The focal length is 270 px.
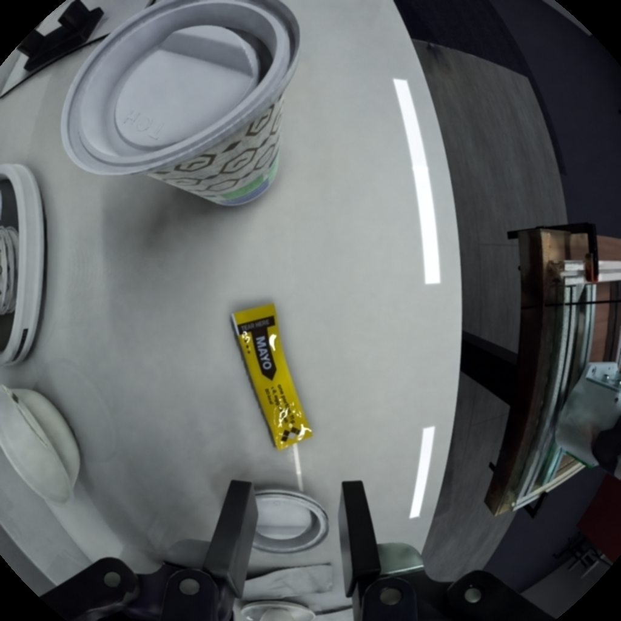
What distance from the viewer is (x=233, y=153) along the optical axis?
85 millimetres

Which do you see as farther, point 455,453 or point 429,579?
point 455,453

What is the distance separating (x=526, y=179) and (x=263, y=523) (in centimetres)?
169.2

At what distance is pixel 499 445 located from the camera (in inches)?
47.54

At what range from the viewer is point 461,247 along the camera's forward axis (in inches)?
40.89

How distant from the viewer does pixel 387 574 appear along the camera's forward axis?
43 millimetres

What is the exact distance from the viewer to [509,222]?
1.03m

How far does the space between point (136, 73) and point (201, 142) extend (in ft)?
0.21

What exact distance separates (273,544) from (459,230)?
1.22 meters

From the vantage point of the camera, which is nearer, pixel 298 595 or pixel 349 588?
pixel 349 588

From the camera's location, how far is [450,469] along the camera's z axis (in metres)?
1.20

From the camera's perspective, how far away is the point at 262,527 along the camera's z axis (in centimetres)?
19.9

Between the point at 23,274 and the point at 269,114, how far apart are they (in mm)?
245

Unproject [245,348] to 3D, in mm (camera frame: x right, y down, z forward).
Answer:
(-44, 26, 179)

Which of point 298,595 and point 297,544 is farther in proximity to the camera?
point 298,595

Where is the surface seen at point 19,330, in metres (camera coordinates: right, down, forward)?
(-0.269, 0.018, 0.147)

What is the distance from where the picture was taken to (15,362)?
6.59 inches
